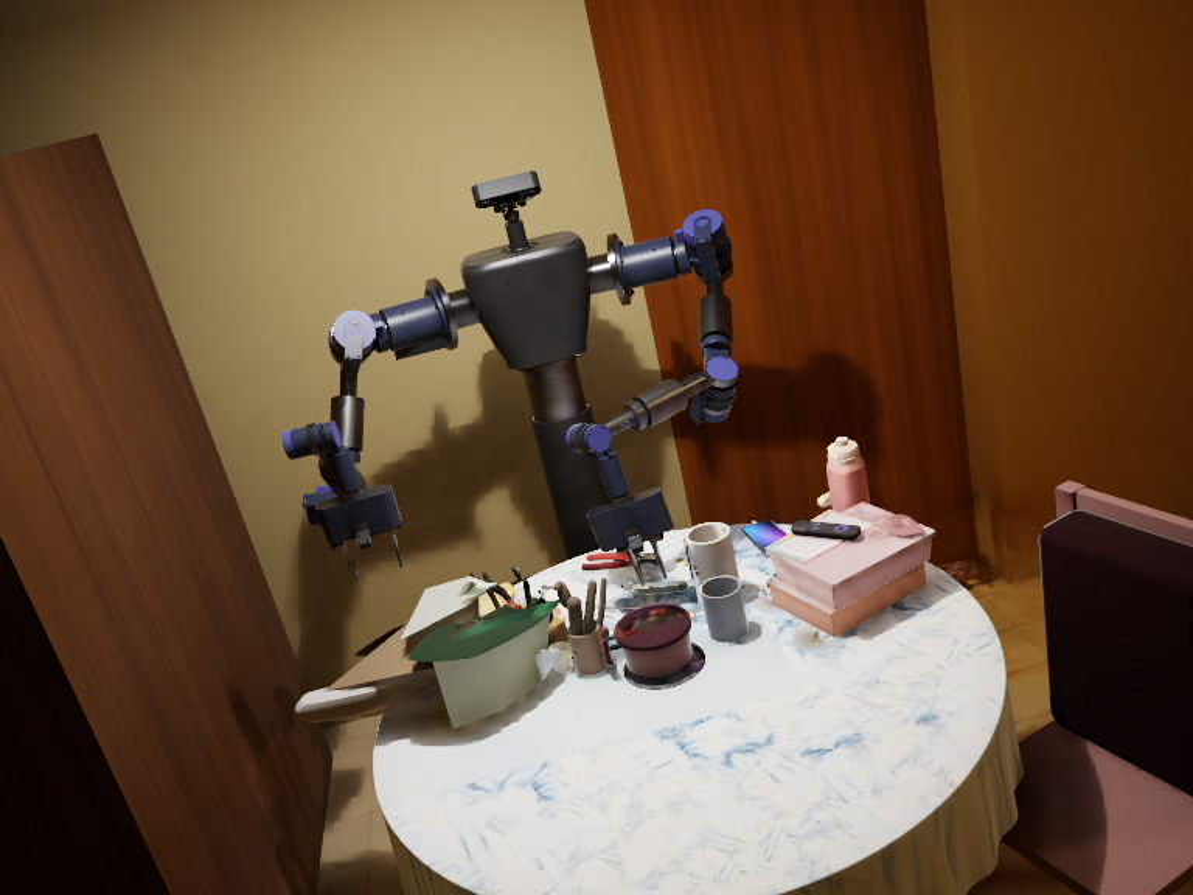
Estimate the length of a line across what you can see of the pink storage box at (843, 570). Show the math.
Real span ≈ 28.2 cm
Opposite edges: (786, 583), (930, 551)
Apparent span = sqrt((930 - 786)^2 + (583 - 551)^2) = 148 px
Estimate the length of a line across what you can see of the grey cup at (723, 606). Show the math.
Real span ≈ 12.7 cm
Opposite edges: (718, 576), (729, 641)
Apparent span = sqrt((729 - 718)^2 + (641 - 576)^2) = 66 px
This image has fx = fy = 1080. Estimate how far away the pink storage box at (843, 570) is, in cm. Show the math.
Distance from the camera = focal length * real span / apparent span = 1080 * 28.2 / 148 = 205.8 cm
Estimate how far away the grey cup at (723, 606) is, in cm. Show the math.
Distance from the camera = focal length * real span / apparent span = 1080 * 12.7 / 66 = 207.8 cm
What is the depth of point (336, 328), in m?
2.422
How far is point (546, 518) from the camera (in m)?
3.288
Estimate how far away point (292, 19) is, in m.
2.723
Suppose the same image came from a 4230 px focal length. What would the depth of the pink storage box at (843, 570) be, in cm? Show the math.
Distance from the camera = focal length * real span / apparent span = 4230 * 28.2 / 148 = 806.0 cm
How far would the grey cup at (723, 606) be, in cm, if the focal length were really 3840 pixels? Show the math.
Distance from the camera = focal length * real span / apparent span = 3840 * 12.7 / 66 = 738.9 cm
